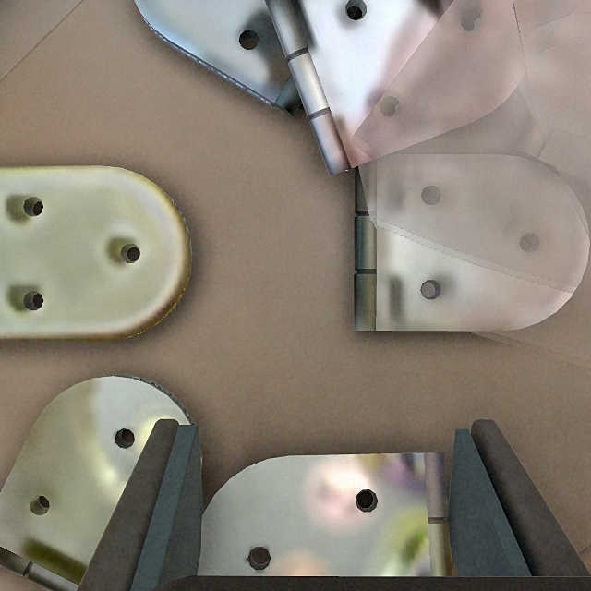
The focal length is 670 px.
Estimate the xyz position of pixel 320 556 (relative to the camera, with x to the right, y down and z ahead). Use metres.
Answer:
(0.004, 0.043, 0.109)

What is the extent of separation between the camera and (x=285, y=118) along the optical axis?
0.130 meters

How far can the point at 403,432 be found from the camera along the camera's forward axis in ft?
0.423

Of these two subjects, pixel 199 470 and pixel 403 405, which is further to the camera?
pixel 403 405

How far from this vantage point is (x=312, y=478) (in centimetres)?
11.2

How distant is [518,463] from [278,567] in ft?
0.139

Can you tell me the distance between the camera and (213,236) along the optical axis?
129 millimetres

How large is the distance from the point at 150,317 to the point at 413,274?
0.162ft

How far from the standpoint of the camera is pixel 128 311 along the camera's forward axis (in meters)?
0.123

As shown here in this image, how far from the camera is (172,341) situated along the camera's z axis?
0.424ft

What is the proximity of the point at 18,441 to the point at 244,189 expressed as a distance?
0.066 meters

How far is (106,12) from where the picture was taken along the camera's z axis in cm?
13.0

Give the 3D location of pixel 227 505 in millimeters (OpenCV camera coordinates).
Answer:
(-11, 35, 111)

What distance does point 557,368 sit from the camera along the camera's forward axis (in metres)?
0.129

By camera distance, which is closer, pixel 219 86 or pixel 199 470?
pixel 199 470

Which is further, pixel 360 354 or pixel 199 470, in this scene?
pixel 360 354

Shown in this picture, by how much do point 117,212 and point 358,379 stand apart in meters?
0.055
